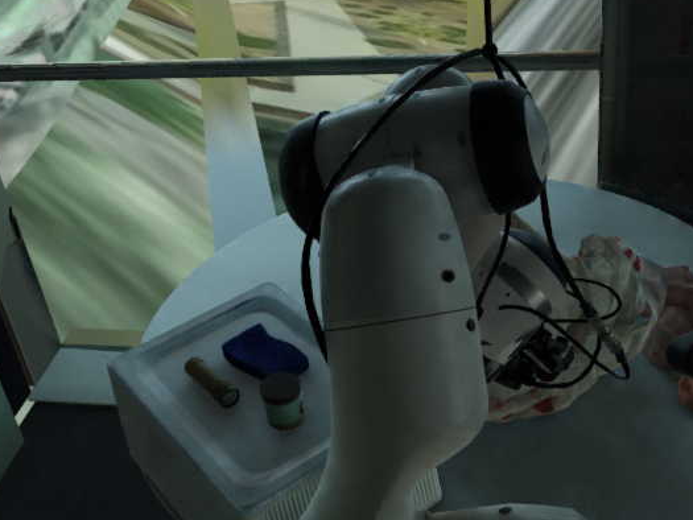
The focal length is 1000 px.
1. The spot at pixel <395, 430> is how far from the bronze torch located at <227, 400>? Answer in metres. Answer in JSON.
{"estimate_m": 0.60}
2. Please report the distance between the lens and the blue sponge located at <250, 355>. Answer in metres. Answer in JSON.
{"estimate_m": 1.28}
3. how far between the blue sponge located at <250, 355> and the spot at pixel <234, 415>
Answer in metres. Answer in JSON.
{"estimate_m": 0.09}
